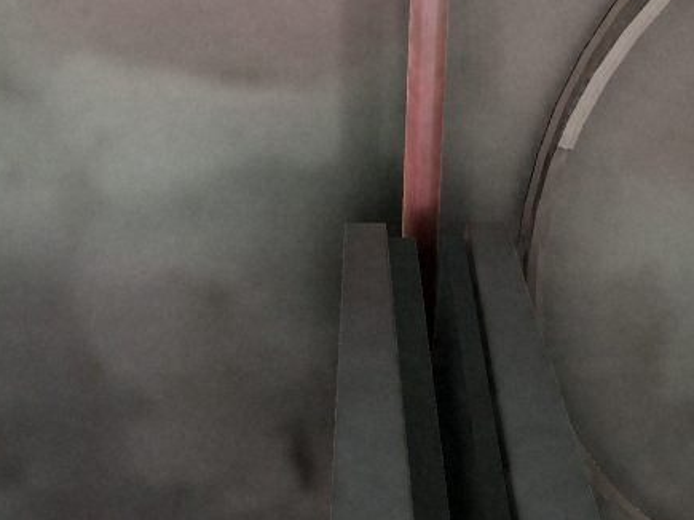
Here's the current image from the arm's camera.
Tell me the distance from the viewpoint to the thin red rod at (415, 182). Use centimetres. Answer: 13.2 centimetres
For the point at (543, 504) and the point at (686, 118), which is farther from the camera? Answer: the point at (686, 118)
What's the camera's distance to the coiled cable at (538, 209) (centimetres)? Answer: 14.3 centimetres
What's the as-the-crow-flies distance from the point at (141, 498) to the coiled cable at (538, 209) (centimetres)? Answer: 6.1 centimetres
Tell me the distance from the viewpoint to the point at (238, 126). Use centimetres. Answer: 14.1 centimetres
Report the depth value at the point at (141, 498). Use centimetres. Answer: 15.8 centimetres
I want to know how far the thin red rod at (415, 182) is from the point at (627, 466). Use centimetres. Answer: 5.2 centimetres
